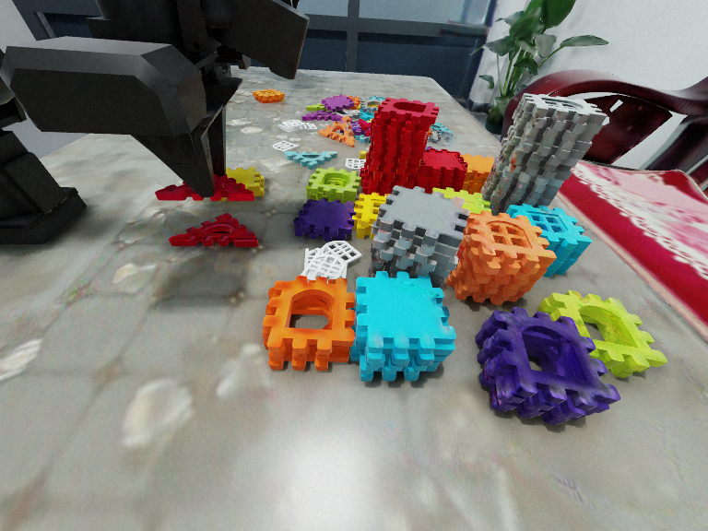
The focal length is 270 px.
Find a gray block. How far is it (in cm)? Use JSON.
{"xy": [422, 218], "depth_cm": 16.5}
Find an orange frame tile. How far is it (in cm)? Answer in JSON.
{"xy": [336, 358], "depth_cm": 16.5}
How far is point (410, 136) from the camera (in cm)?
24.7
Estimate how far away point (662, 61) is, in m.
1.007
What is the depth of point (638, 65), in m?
1.090
